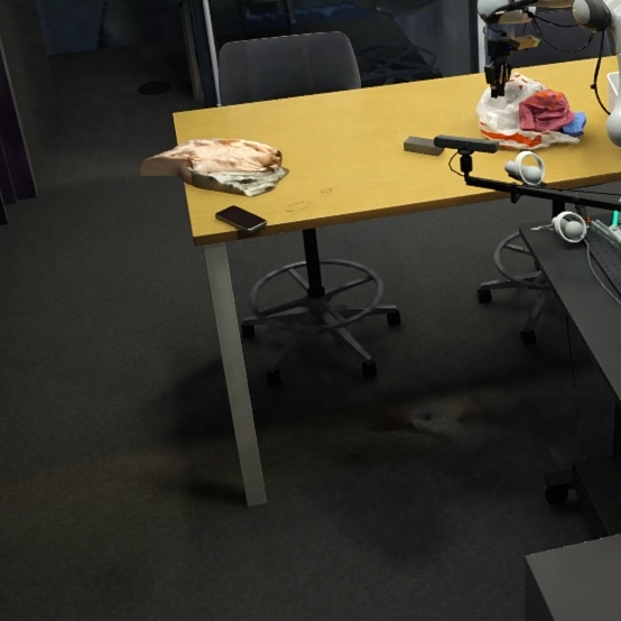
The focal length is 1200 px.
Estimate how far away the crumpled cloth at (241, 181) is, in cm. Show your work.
Real span: about 26.1 cm
Edge pixels: (191, 182), (280, 181)
Apparent span = sqrt((280 - 191)^2 + (182 - 181)^2) = 89 px
Distance = focal length * real span / apparent span = 1200 * 26.1 / 89 = 351.9 cm
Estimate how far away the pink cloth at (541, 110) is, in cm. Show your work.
Real span: about 16.6 cm
Edge pixels: (519, 114), (569, 107)
Apparent span = sqrt((569 - 519)^2 + (114 - 107)^2) = 50 px
Distance = focal length * real span / apparent span = 1200 * 16.6 / 50 = 398.4 cm
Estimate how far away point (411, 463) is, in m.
4.043
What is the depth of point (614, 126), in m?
3.182
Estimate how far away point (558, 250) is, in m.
3.424
